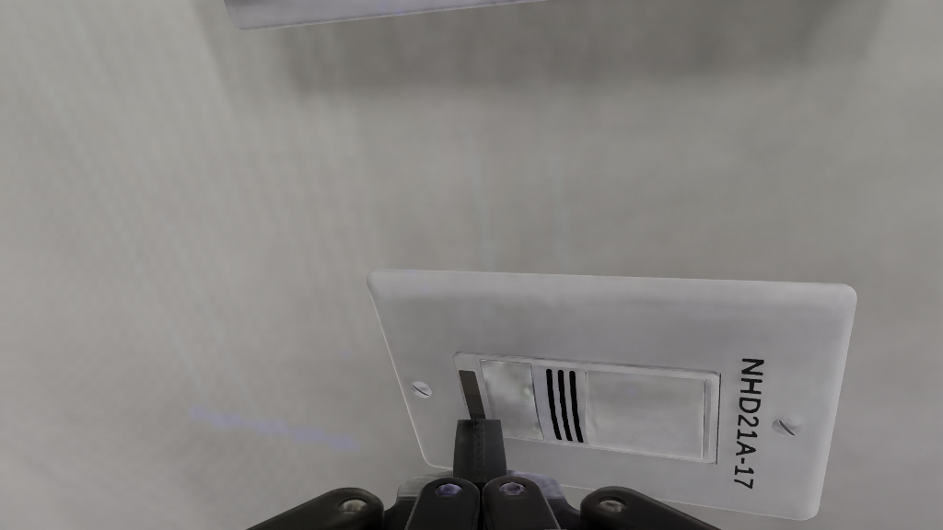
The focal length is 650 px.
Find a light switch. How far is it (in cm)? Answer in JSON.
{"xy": [741, 376], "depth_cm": 15.2}
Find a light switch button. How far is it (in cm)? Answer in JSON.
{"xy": [499, 382], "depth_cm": 17.6}
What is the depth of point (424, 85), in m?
0.140
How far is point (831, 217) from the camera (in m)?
0.130
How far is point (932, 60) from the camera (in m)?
0.109
